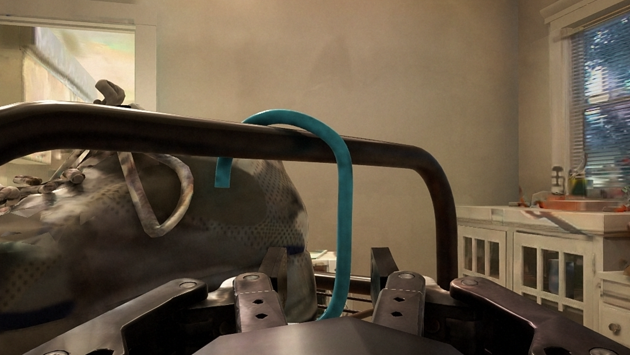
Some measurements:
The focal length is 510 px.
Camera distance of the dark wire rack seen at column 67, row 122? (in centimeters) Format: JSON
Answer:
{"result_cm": 14.3}
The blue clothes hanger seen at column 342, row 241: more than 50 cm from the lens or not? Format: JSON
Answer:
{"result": false}
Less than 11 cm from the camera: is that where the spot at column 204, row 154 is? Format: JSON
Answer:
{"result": false}
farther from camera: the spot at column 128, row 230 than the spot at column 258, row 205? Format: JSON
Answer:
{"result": false}
